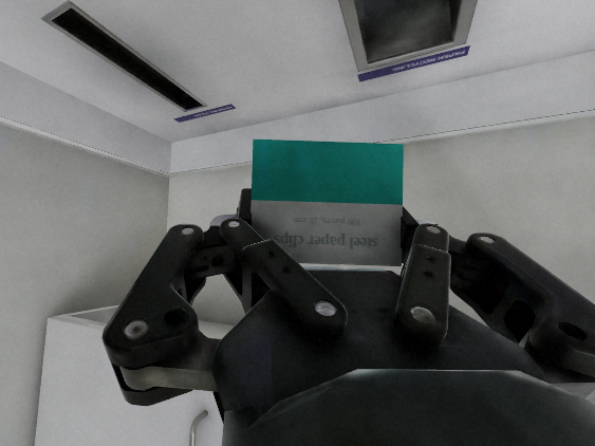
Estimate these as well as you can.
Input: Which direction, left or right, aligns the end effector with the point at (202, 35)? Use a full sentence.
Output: In the photo, the point at (202, 35) is found to the left of the gripper.
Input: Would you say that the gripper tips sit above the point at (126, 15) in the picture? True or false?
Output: False.
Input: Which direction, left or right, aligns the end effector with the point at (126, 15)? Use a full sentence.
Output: In the photo, the point at (126, 15) is found to the left of the gripper.
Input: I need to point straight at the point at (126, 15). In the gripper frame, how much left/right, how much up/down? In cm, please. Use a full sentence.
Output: To line the gripper up with the point at (126, 15) in its own frame, it should move 22.9 centimeters left and 12.4 centimeters up.
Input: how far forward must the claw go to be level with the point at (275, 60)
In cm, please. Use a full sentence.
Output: The forward offset of the point at (275, 60) from the gripper's fingertips along the tool axis is 42.5 centimeters.
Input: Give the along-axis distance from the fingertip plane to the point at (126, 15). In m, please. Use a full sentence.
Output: Along where the gripper points, the separation between its tips and the point at (126, 15) is 0.346 meters.
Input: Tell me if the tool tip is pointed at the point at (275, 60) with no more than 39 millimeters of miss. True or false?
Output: false
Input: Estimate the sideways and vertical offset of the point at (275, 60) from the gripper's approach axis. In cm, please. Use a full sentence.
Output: The alignment correction needed for the point at (275, 60) in the gripper frame is 1.0 centimeters left and 6.5 centimeters up.
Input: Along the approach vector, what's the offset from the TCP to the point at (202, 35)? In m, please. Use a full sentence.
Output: Along the tool axis, the point at (202, 35) sits beyond the tool tip by 0.377 meters.
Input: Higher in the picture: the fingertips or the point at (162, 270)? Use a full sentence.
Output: In the picture, the fingertips appear higher than the point at (162, 270).
